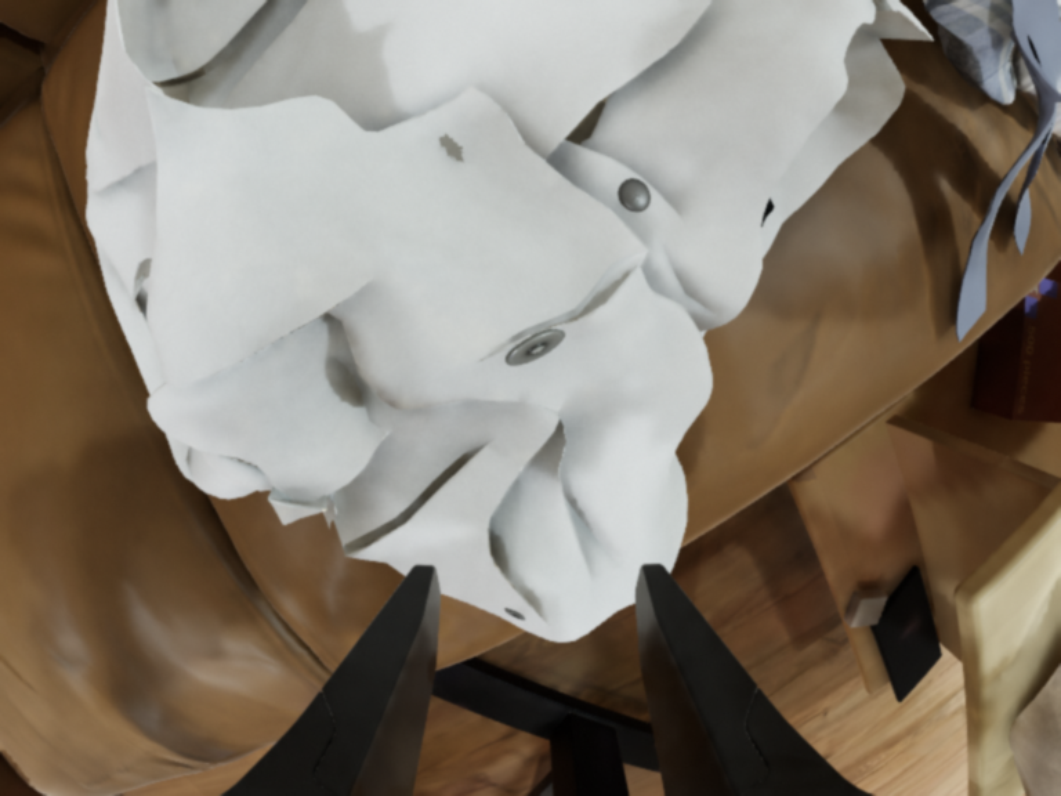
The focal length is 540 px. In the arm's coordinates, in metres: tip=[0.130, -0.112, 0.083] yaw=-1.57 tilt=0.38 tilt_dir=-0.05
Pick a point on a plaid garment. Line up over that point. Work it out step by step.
Plaid garment: pixel (988, 31)
Going straight down, the gripper lands at: (532, 491)
Error right in the image ≈ 0.214 m
Error up in the image ≈ 0.198 m
Image right, in the arm's axes = (cos(yaw), sin(yaw)) = (cos(-1.57), sin(-1.57)) = (0.001, -1.000)
Image up, in the arm's axes = (-sin(yaw), cos(yaw)) = (1.000, 0.001)
Move = error right * image right + error up * image up = 0.214 * (0.001, -1.000) + 0.198 * (1.000, 0.001) = (0.198, -0.214) m
New position = tip + move = (0.130, -0.112) + (0.198, -0.214) = (0.328, -0.326) m
Distance to move = sqrt(0.198^2 + (-0.214)^2) = 0.292 m
Lined up before moving (within 0.02 m)? 0.292 >= 0.02, so no
